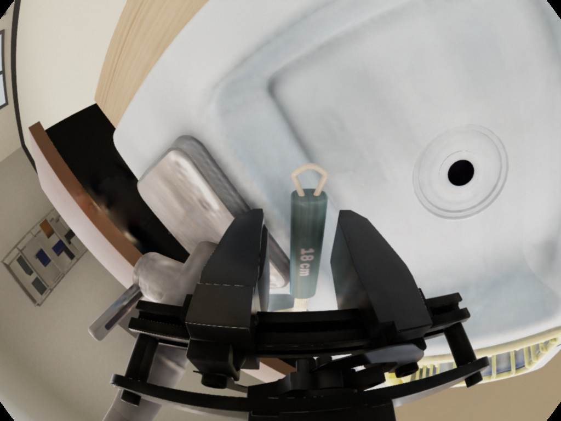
camera range to the surface at (366, 69) - 97 mm
farther one between the spatula at (311, 228) and the surface at (330, 161) - The surface at (330, 161)
relative depth the surface at (426, 372) wrt the surface at (481, 278) - 67 mm
the yellow basket at (487, 353) camera depth - 100 mm
the surface at (472, 64) vs the surface at (506, 312) nearer camera - The surface at (472, 64)
the surface at (450, 232) observed depth - 133 mm
Euclidean distance the spatula at (311, 228) to the yellow basket at (487, 353) - 172 mm
the surface at (506, 312) → the surface at (481, 278) length - 37 mm
